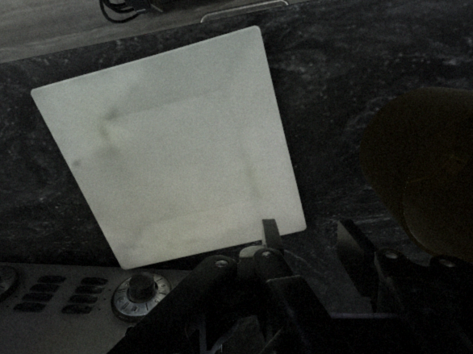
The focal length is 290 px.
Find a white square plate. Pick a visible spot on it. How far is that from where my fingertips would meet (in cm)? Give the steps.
Where the fingertips would meet: at (306, 235), depth ≈ 16.3 cm
White square plate: at (215, 143), depth ≈ 25.2 cm
Forward = object depth - fingertip depth = 25.2 - 16.3 = 8.9 cm
Right of the fingertips ≈ -5.8 cm
Down from the fingertips ≈ -5.4 cm
Distance = √(forward² + right² + down²) = √(8.9² + (-5.8)² + (-5.4)²) = 11.9 cm
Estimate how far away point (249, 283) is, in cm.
11.0
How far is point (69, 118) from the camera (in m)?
0.237
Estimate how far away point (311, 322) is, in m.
0.075
